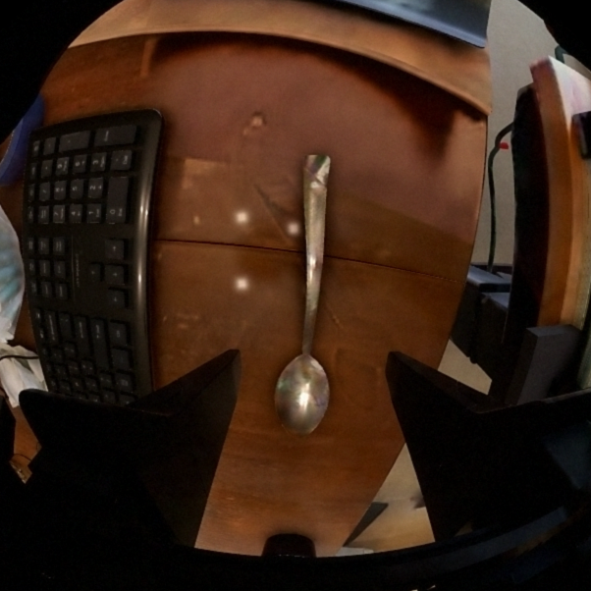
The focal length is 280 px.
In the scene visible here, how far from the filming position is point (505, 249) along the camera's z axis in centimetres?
90.2

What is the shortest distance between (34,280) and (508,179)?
1.32m

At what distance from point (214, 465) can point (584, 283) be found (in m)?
0.28

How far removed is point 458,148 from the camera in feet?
0.54

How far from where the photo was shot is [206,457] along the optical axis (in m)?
0.07

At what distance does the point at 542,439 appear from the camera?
36 mm

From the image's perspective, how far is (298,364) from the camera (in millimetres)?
211

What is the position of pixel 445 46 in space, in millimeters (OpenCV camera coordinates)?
(113, -191, 134)

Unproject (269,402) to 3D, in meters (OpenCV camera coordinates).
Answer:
(-0.022, 0.089, 0.224)

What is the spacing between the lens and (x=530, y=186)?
0.19 meters

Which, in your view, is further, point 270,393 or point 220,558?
point 270,393

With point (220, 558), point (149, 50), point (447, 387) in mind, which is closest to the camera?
point (220, 558)

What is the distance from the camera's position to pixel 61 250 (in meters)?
0.17

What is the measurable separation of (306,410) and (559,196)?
0.919ft

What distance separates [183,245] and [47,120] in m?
0.20

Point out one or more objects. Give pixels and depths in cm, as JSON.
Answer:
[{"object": "silver spoon", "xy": [295, 388], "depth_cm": 21.5}, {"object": "black keyboard", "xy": [105, 352], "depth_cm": 19.6}]

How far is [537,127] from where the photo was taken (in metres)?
0.16

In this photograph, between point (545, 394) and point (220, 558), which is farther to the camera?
point (545, 394)
